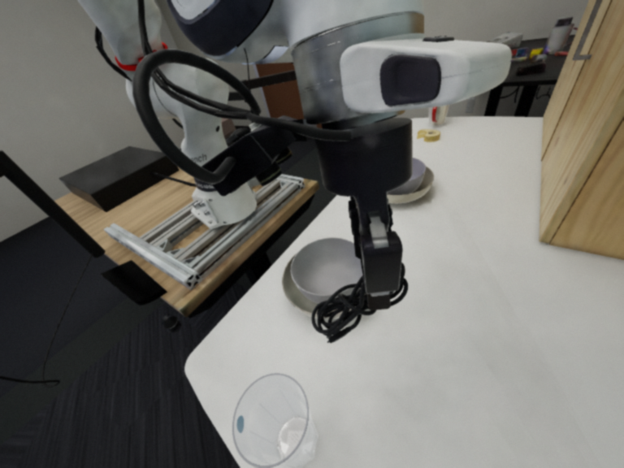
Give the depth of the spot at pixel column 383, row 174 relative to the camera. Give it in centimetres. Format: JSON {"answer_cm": 18.1}
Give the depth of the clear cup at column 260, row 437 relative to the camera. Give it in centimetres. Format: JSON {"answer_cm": 35.0}
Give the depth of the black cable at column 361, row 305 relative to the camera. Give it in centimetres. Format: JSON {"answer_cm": 25.9}
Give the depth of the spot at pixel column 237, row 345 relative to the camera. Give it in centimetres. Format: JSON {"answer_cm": 54.0}
